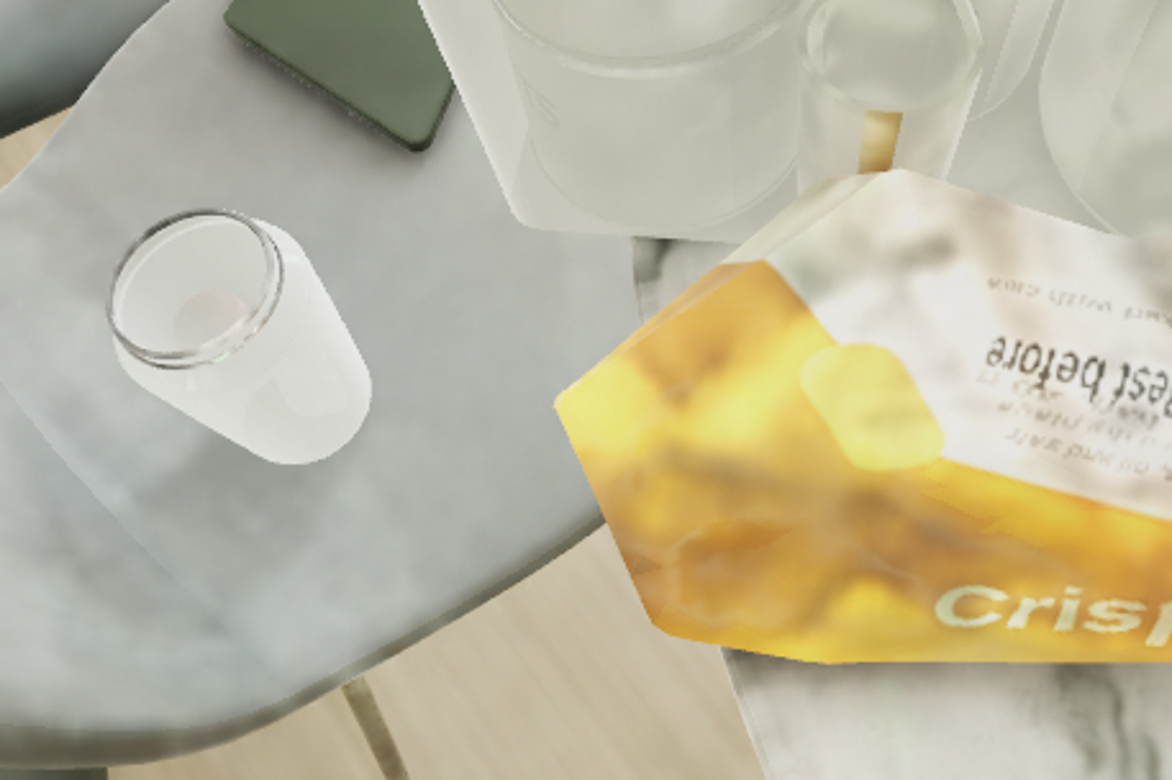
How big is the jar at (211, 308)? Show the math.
Real size ≈ 14.7 cm
Edge pixels: (122, 254), (369, 404)
Size in the image = √((369 - 122)² + (404 - 254)²) = 289 px
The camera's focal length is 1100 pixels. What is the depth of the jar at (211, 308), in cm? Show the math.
Depth = focal length · real size / size in the image = 1100 · 14.7 / 289 = 56.0 cm
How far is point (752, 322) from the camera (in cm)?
23.5
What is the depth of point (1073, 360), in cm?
21.0
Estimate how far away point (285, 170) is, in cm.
69.0
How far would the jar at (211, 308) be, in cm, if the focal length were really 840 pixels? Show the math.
Depth = focal length · real size / size in the image = 840 · 14.7 / 289 = 42.7 cm
